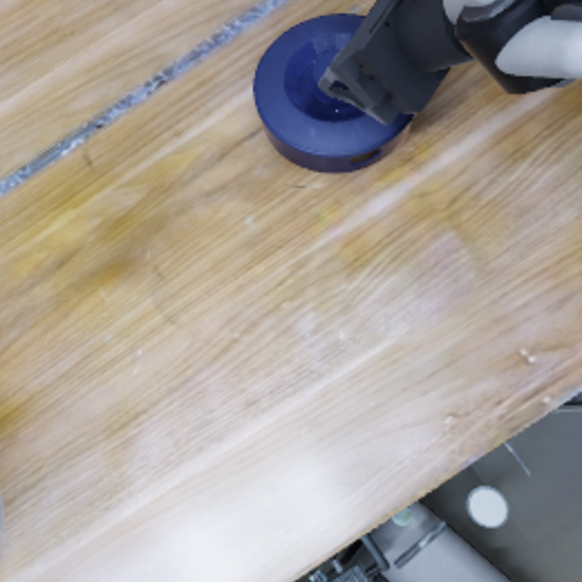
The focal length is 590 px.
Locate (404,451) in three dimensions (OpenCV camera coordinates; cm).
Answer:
(8.5, 12.6, 52.4)

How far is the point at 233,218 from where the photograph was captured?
575mm

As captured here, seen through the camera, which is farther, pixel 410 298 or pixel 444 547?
pixel 444 547

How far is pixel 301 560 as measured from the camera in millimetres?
508

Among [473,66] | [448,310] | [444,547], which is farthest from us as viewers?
[444,547]

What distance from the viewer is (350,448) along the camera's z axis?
525 mm

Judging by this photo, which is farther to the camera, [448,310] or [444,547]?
[444,547]

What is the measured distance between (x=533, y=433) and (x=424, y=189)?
94.7cm

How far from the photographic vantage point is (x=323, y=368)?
1.773ft

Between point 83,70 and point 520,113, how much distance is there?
1.509ft

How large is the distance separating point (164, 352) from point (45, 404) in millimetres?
124

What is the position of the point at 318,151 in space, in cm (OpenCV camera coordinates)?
(2.2, -13.1, 53.6)

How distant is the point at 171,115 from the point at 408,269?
0.290 m

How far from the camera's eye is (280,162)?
0.586 meters

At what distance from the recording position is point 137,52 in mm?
625

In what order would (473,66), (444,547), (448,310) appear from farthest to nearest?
(444,547)
(473,66)
(448,310)

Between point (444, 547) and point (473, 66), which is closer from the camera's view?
point (473, 66)

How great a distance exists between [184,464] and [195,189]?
0.261 metres

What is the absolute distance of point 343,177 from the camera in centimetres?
57.9

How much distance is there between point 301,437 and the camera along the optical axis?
52.8 cm

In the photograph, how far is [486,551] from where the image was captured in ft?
4.326

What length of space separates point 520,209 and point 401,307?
0.458 ft

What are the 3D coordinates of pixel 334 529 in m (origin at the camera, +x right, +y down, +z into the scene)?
(0.028, 0.187, 0.513)
